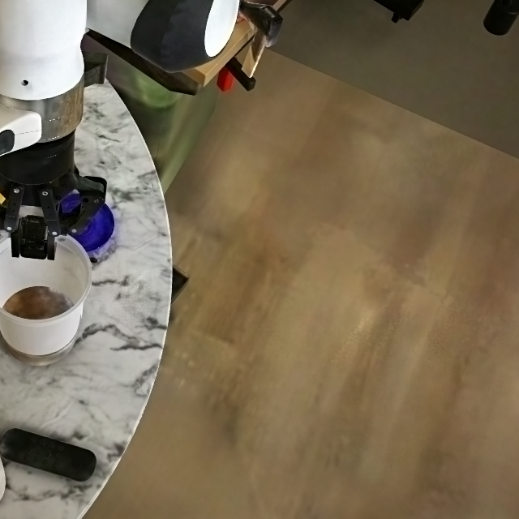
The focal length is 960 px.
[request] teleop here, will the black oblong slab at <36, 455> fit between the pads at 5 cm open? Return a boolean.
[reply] true
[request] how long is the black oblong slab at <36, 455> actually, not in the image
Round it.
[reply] roughly 11 cm
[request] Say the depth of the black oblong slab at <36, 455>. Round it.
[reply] roughly 104 cm
